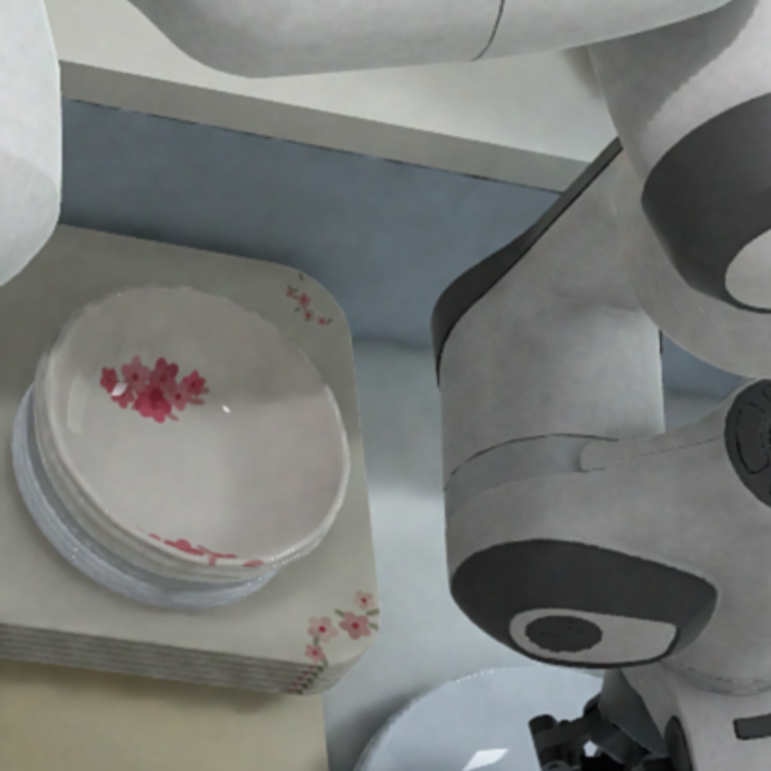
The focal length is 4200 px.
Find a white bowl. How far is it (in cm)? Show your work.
Location: (197, 452)
Edges: (49, 354), (340, 499)
Apparent span = sqrt((340 - 49)^2 + (499 - 354)^2) = 325 px
Real span ≈ 15.9 cm
Distance = focal length * real span / apparent span = 4200 * 15.9 / 325 = 205.5 cm
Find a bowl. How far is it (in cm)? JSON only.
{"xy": [88, 522], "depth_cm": 199.8}
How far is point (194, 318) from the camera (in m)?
2.093
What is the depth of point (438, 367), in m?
1.814
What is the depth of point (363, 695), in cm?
215.7
